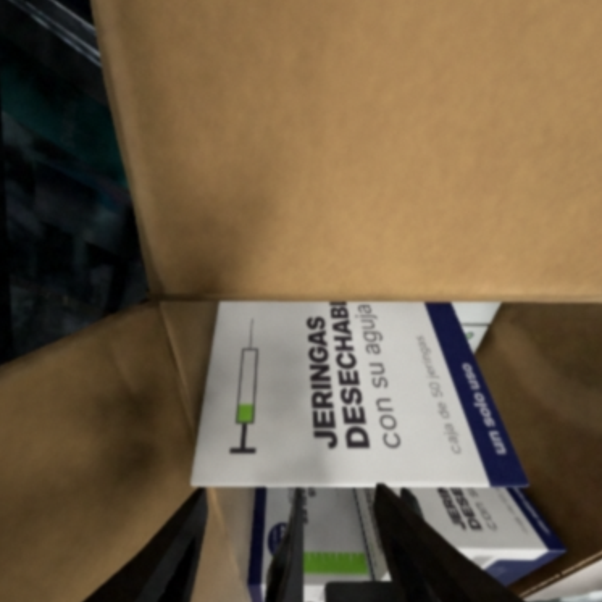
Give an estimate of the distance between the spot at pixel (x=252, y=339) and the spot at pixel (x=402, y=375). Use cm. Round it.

Roughly 10 cm

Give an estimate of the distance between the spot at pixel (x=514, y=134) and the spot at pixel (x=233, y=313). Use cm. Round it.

Roughly 16 cm

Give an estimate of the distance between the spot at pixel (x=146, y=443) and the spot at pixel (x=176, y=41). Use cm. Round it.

Roughly 14 cm

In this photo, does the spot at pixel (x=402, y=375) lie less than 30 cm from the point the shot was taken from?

Yes

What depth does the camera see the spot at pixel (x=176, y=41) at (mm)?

Roughly 75 mm

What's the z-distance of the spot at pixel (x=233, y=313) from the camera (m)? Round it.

Roughly 0.18 m

